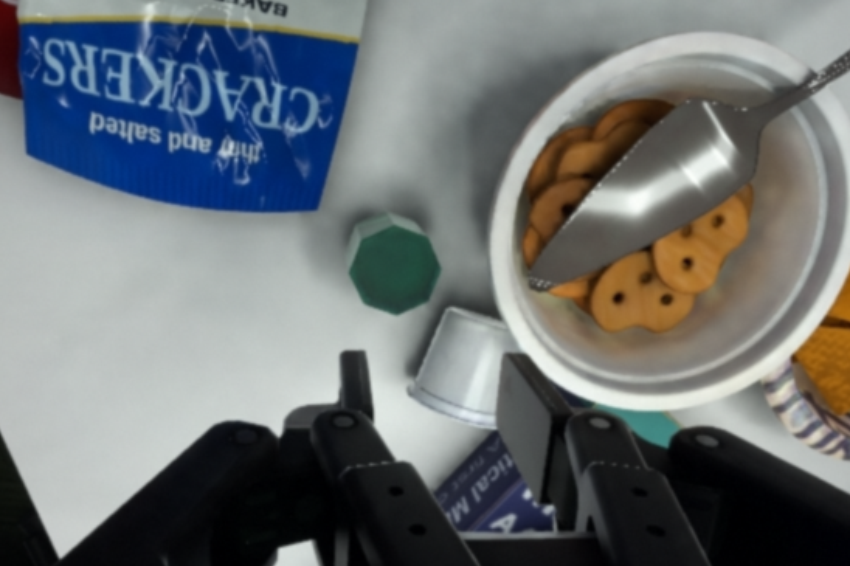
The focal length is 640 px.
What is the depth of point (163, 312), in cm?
31.5
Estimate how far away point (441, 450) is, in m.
0.345
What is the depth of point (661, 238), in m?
0.284
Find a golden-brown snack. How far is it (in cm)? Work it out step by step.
Pixel: (720, 241)
Endpoints: (659, 279), (749, 225)
Span in pixels = √((749 - 659)² + (279 - 225)²) = 105 px
Physical span ≈ 4.8 cm
Depth = focal length · physical span / span in pixels = 640 · 4.8 / 105 = 29.3 cm
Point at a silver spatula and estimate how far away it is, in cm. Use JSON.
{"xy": [683, 191], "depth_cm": 27.4}
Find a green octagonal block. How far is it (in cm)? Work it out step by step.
Pixel: (396, 256)
Endpoints: (352, 280), (431, 244)
Span in pixels = √((431 - 352)² + (280 - 244)²) = 87 px
Physical span ≈ 3.7 cm
Depth = focal length · physical span / span in pixels = 640 · 3.7 / 87 = 27.2 cm
